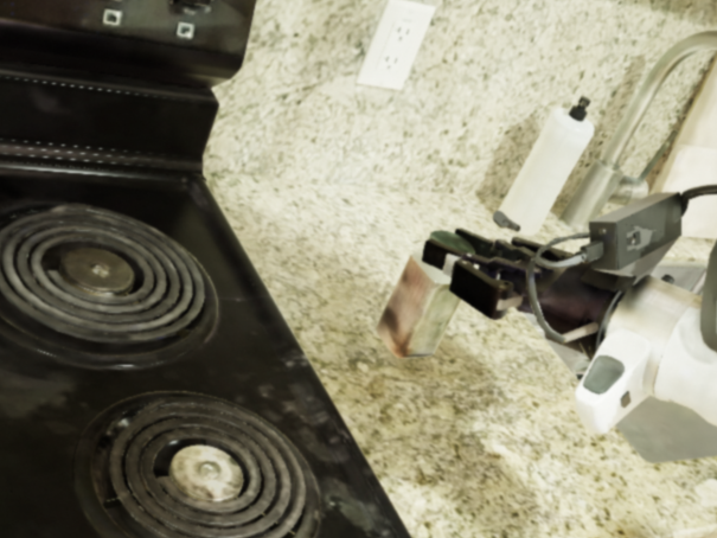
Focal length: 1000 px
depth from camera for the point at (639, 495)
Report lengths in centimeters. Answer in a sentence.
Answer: I'd say 101.8 centimeters.
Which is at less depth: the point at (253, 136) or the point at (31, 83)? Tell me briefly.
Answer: The point at (31, 83), by the look of it.
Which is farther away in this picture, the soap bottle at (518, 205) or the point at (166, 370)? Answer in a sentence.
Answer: The soap bottle at (518, 205) is further away.
